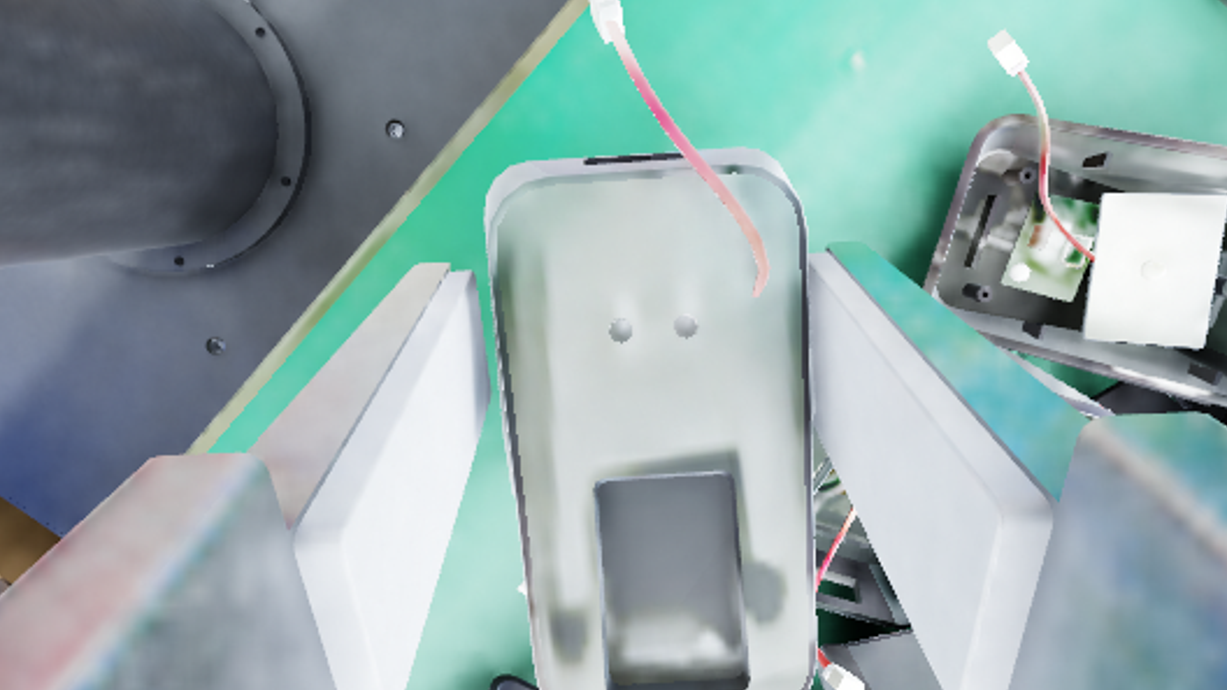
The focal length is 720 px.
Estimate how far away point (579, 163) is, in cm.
8.9
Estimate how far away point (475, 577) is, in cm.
16.5
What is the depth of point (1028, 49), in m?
0.143
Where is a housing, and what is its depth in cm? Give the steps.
Pixel: (600, 372)
Endpoints: (497, 357), (810, 339)
Apparent size = √((810 − 497)² + (357 − 339)²) = 314 px
Real size ≈ 3.4 cm
Distance from the camera = focal length × real size ÷ apparent size = 720 × 3.4 ÷ 314 = 7.8 cm
